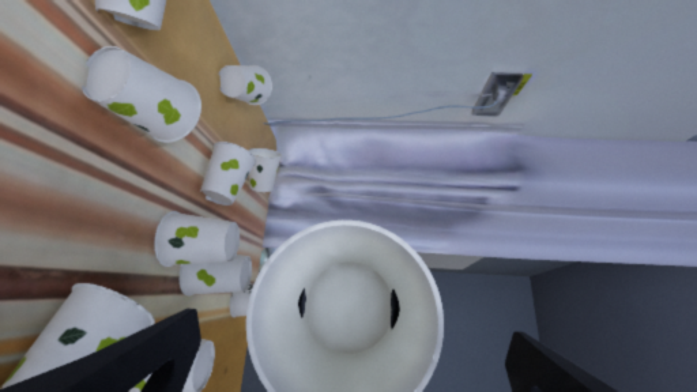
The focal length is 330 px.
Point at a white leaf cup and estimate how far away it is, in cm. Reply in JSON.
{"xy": [149, 104], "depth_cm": 30.6}
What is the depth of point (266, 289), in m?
0.133
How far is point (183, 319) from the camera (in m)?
0.095
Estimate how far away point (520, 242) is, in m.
0.839
